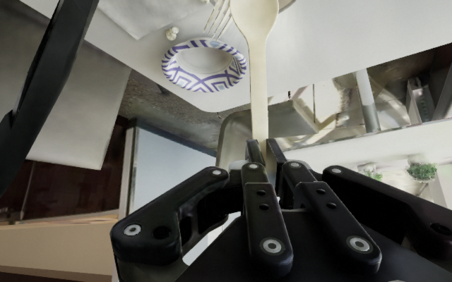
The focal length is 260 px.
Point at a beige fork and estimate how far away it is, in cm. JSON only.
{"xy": [223, 8], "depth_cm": 22.9}
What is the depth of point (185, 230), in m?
0.111
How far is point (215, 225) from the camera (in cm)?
12.2
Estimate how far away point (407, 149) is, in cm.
108.0
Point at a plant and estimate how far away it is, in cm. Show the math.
Position in the image: (423, 166)
Endpoints: (419, 182), (422, 153)
Size in pixels = √((422 - 419)² + (182 - 153)²) = 29 px
True size ≈ 12.6 cm
Distance = focal length × true size / size in pixels = 260 × 12.6 / 29 = 113.0 cm
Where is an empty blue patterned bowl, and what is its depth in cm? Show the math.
Position in the image: (210, 57)
Endpoints: (161, 64), (247, 64)
Size in pixels = 247 - 161 = 86 px
True size ≈ 14.6 cm
Distance = focal length × true size / size in pixels = 260 × 14.6 / 86 = 44.1 cm
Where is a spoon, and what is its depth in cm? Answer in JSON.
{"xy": [252, 16], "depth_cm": 19.9}
